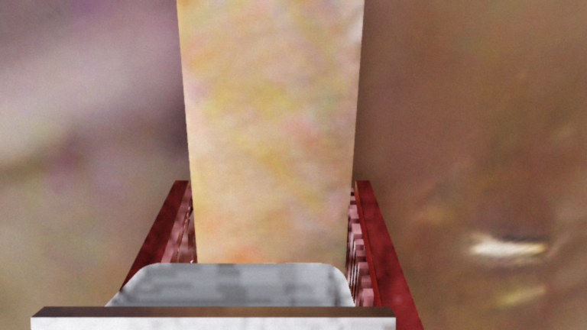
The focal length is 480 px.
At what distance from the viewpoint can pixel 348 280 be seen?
12.5cm

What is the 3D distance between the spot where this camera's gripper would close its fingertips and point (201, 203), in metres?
0.023

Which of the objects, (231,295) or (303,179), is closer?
(231,295)

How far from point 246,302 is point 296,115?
79 mm

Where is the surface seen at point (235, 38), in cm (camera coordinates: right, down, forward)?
(-1.3, -2.9, 11.1)

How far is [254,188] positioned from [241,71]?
0.030 meters

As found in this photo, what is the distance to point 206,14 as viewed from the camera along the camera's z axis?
0.109m

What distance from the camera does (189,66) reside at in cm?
11.3

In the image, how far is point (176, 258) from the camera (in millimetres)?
110

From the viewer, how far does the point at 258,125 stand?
0.387 ft

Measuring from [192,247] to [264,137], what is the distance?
0.036 metres

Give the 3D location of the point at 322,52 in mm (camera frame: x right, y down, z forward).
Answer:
(7, -26, 112)

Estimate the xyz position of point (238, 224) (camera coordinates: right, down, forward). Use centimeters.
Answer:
(-1.5, 1.6, 12.7)

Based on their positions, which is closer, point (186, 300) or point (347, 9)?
point (186, 300)

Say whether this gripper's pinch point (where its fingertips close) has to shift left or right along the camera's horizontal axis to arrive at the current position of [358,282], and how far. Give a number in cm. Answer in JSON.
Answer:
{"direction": "right", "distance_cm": 2.1}

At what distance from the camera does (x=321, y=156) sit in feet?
0.397

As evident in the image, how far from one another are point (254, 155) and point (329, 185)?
0.021 m

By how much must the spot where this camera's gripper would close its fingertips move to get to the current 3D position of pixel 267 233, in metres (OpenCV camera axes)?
(-0.001, 0.004, -0.011)

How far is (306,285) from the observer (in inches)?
1.81

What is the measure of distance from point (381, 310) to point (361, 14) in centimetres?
8.6

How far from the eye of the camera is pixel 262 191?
12.4 cm

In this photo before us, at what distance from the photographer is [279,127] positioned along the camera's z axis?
0.118m

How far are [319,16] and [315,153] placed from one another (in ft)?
0.109
